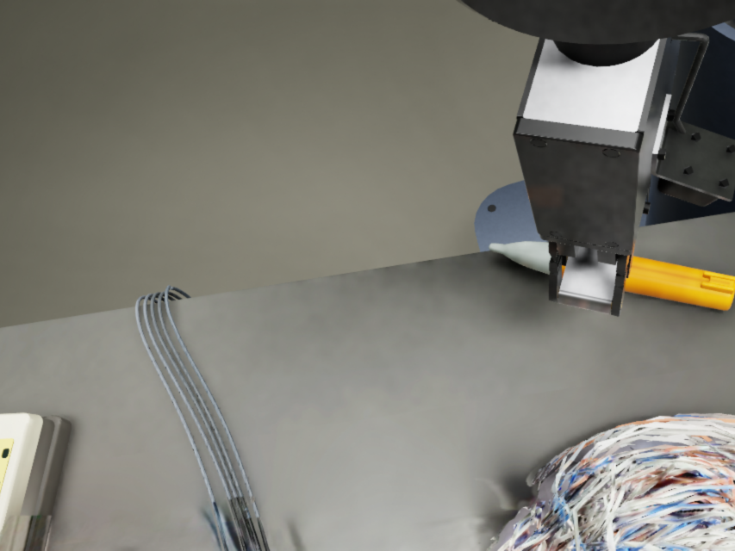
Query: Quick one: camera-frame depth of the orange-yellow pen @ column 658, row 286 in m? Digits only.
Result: 0.43
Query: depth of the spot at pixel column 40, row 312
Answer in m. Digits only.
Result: 1.56
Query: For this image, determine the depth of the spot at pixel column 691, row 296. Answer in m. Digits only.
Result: 0.42
